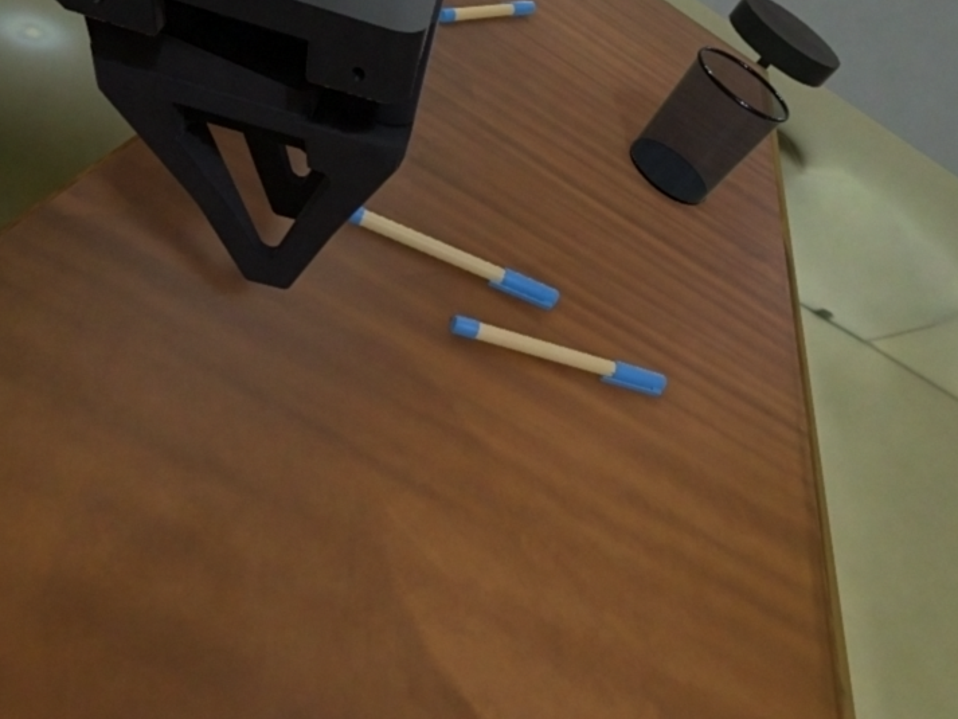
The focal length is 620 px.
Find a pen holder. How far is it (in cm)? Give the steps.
Pixel: (684, 148)
Endpoints: (647, 181), (756, 72)
Size in the image = √((756 − 647)² + (181 − 72)²) = 154 px
Physical size ≈ 12.6 cm
Depth = focal length × physical size ÷ size in the image = 620 × 12.6 ÷ 154 = 50.7 cm
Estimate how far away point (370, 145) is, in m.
0.134
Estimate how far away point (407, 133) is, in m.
0.139
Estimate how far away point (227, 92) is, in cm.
12.9
